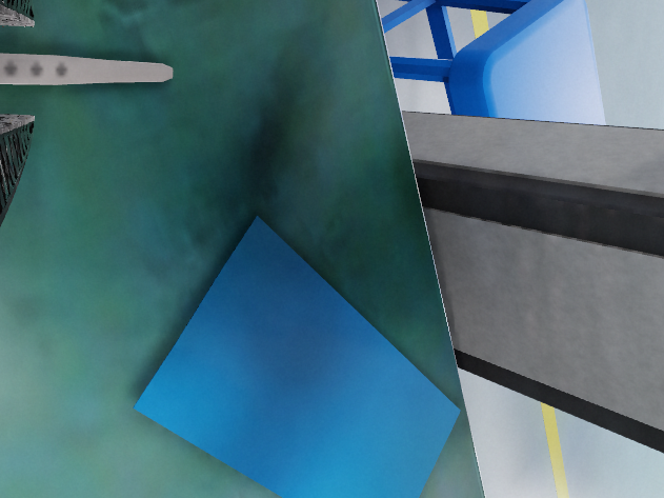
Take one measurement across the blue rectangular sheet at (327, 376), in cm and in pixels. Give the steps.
Real size ~ 8.4 cm
Endpoints: (260, 483), (365, 319)
Apparent size = sqrt((365 - 260)**2 + (483 - 319)**2) = 195 px
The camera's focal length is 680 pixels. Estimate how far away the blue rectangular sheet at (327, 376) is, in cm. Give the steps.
Distance from the camera = focal length * real size / apparent size = 680 * 8.4 / 195 = 29.3 cm
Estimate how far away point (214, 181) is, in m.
0.260
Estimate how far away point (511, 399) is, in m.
1.791
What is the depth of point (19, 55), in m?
0.207
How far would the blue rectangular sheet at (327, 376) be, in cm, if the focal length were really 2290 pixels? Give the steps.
Distance from the camera = focal length * real size / apparent size = 2290 * 8.4 / 195 = 98.6 cm
